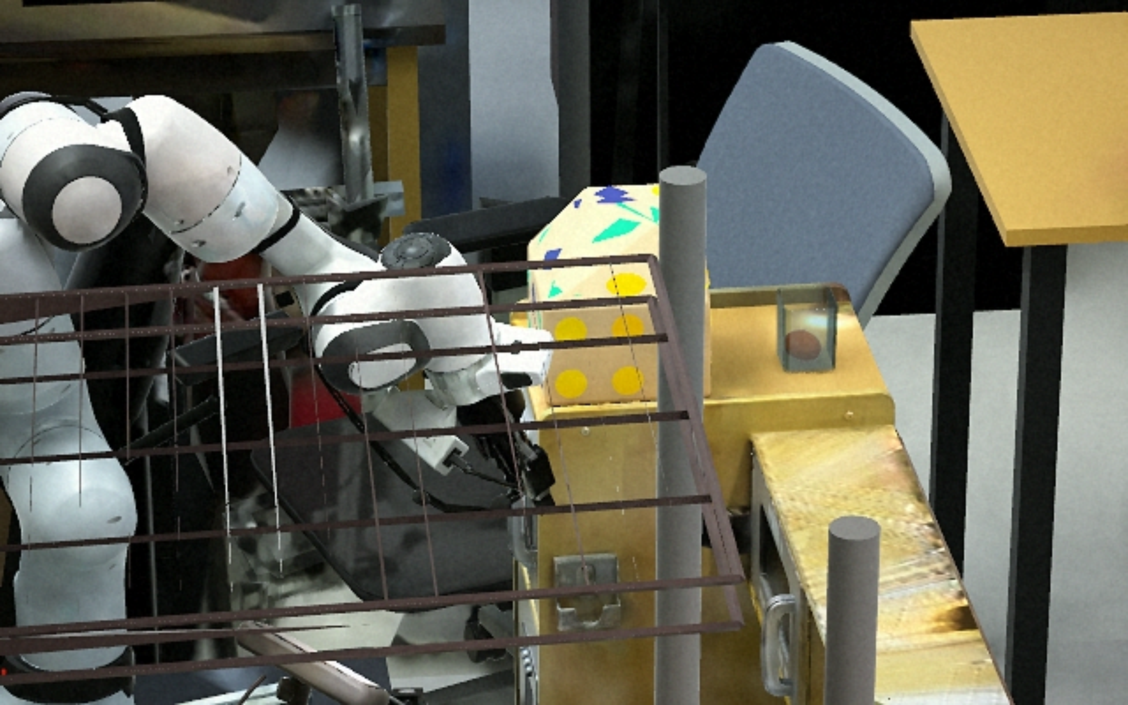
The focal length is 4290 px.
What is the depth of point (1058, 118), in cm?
550.3
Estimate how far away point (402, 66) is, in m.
6.360
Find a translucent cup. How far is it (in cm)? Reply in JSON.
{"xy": [818, 341], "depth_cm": 464.8}
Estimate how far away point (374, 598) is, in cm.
532.8
